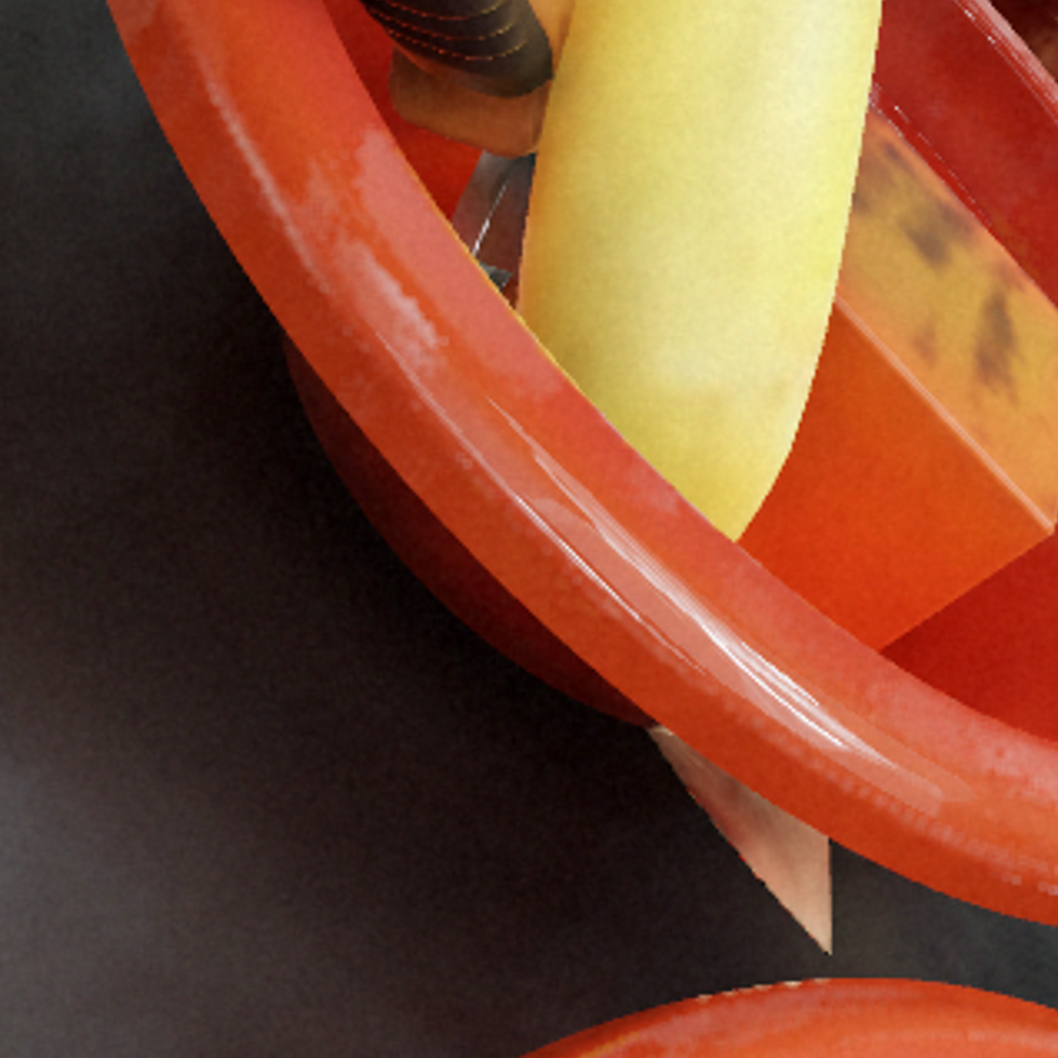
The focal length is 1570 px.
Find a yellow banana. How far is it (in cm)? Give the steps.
Position in the image: (627, 211)
Edge pixels: (549, 99), (858, 156)
Apparent size = √((858 − 549)² + (156 − 99)²) = 314 px
Physical size ≈ 2.8 cm
Distance = focal length × physical size / apparent size = 1570 × 2.8 / 314 = 14.0 cm
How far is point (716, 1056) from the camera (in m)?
0.092
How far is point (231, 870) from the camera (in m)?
0.137
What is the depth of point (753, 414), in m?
0.145
